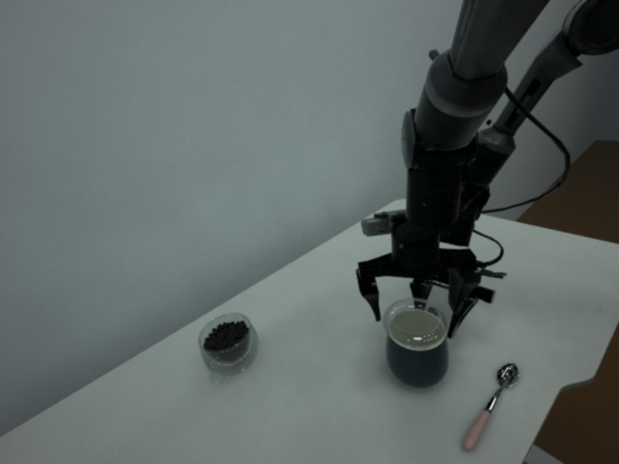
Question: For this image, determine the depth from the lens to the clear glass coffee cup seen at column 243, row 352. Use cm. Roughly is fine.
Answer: About 52 cm from the camera.

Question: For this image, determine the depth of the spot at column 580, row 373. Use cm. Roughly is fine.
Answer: About 46 cm from the camera.

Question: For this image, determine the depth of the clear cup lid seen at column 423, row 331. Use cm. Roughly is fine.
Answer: About 46 cm from the camera.

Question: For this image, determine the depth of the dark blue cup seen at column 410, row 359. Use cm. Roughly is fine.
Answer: About 45 cm from the camera.

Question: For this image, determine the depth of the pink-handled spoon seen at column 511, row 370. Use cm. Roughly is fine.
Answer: About 48 cm from the camera.

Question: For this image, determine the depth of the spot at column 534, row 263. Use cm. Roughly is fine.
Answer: About 68 cm from the camera.

